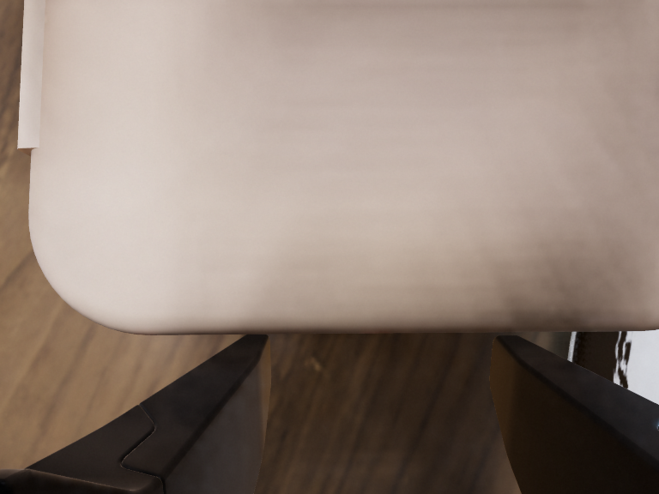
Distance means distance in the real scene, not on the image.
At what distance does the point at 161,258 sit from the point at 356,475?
116 millimetres

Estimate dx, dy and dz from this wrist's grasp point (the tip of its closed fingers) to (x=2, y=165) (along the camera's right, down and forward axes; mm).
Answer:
(-105, -45, 65)

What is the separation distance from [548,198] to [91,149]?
0.06m

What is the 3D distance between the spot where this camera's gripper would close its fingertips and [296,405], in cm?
6.7

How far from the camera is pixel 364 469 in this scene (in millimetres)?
170

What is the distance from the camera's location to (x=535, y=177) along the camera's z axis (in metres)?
0.08

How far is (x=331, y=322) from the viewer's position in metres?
0.08

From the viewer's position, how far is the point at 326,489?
0.17 m

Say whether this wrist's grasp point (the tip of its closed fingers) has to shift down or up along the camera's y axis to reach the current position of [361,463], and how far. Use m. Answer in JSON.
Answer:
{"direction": "down", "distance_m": 0.040}

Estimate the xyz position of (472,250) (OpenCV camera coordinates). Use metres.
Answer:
(0.018, 0.000, 0.076)

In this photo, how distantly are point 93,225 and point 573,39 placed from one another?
0.07 m

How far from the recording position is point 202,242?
7.6 cm

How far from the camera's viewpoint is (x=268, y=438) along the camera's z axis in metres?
0.17

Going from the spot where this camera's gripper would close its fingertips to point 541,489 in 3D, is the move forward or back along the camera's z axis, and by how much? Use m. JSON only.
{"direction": "back", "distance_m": 0.024}

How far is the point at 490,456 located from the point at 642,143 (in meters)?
0.12

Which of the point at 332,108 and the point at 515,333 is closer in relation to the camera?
the point at 332,108

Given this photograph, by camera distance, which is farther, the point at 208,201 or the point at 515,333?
the point at 515,333

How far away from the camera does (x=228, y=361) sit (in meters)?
0.09

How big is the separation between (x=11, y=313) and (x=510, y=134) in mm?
154

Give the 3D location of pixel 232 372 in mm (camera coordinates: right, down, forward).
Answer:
(-14, 18, 88)

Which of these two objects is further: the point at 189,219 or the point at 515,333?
the point at 515,333

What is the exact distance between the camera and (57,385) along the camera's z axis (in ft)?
0.57

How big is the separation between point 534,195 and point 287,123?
32 millimetres

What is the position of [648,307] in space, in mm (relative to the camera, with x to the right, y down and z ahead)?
(40, 8, 76)

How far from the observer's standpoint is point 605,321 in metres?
0.08
